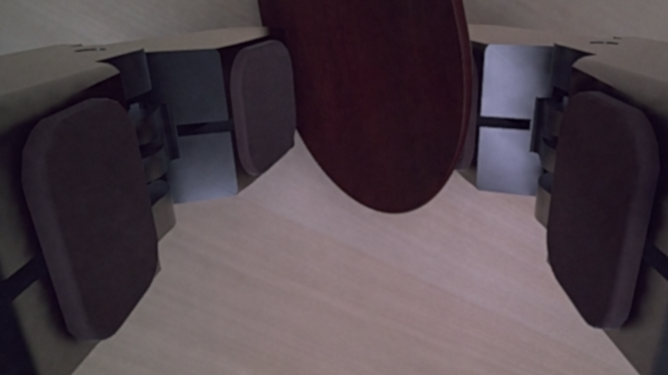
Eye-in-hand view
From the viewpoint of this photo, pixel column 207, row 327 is 0.198 m away.
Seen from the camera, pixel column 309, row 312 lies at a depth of 0.192 m.
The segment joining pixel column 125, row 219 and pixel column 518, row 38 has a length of 0.087 m.
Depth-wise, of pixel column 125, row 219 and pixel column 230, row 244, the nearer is pixel column 125, row 219.
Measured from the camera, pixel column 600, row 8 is 0.142 m away.
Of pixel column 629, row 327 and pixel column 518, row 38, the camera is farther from pixel column 518, row 38.
